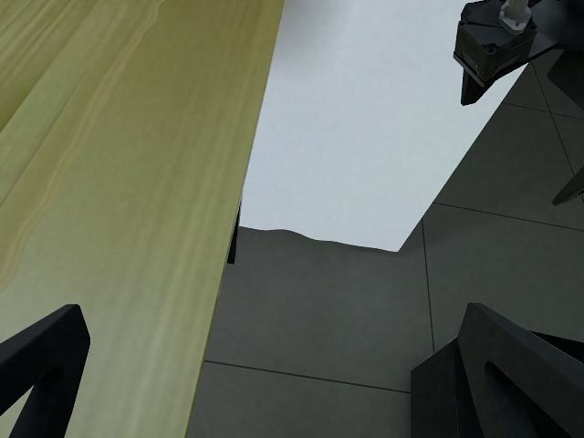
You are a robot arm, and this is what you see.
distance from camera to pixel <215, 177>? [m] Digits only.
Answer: 0.341
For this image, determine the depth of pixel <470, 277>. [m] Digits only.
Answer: 1.228
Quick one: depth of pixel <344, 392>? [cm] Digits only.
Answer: 98.9
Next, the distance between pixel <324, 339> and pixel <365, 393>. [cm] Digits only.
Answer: 15.3
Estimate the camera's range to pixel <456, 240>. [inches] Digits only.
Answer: 51.1
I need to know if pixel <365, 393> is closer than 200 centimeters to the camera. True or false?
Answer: True
